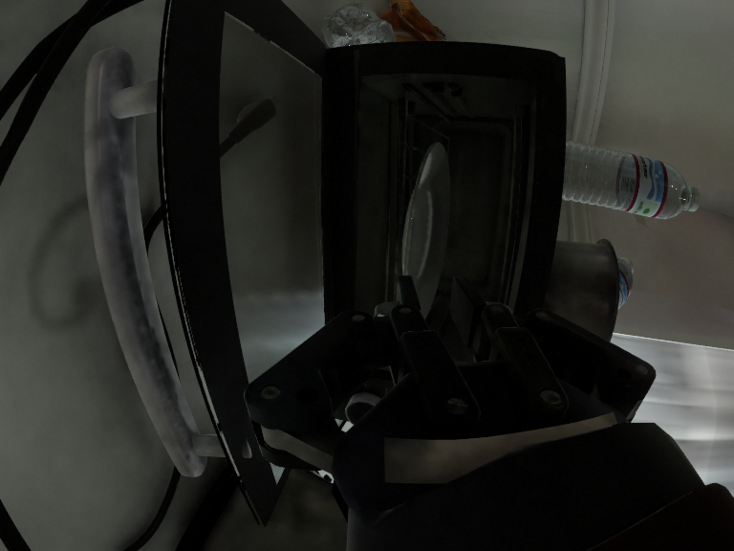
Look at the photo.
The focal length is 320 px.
(1) please estimate depth for the spot at 580,399
Solution: ~2.9 inches
(2) please estimate depth for the black power cord located at 163,512
Solution: ~5.4 inches
(3) Give me the direct distance from the spot at 309,488 to the black power cord located at 163,512.
Solution: ~4.1 inches
